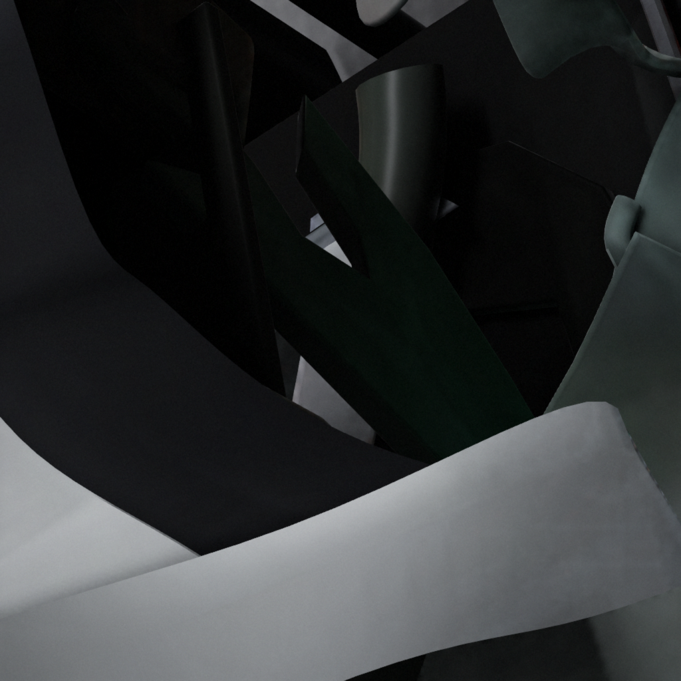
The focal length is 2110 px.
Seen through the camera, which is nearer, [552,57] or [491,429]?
[552,57]

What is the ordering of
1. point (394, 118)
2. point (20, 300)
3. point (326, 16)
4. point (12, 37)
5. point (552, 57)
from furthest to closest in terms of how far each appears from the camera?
point (326, 16)
point (394, 118)
point (552, 57)
point (12, 37)
point (20, 300)

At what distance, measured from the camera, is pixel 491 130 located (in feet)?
1.778

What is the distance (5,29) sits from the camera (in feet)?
1.117

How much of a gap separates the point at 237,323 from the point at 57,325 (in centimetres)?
6.1

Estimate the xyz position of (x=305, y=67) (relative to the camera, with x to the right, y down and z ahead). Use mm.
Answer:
(-30, -232, 1794)

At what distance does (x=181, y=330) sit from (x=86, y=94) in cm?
8.9

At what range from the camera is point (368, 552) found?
0.287m

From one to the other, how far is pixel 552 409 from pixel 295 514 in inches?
5.68

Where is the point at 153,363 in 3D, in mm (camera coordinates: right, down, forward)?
(-28, 3, 314)

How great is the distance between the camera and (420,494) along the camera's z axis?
283mm

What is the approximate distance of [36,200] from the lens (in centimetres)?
31.9

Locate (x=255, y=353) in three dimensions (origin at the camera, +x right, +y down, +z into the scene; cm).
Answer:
(-1.5, 0.2, 36.4)

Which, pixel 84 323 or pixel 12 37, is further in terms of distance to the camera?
pixel 12 37

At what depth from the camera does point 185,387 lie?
31.4 centimetres

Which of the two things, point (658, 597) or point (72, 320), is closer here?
point (72, 320)

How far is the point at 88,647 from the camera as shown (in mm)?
294

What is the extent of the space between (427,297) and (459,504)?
0.564 feet

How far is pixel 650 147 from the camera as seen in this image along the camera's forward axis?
50.6 centimetres

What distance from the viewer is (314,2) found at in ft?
4.897

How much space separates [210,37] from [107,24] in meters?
0.024

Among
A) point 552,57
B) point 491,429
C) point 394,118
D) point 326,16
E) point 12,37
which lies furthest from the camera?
point 326,16

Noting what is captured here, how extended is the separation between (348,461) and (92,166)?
0.396ft
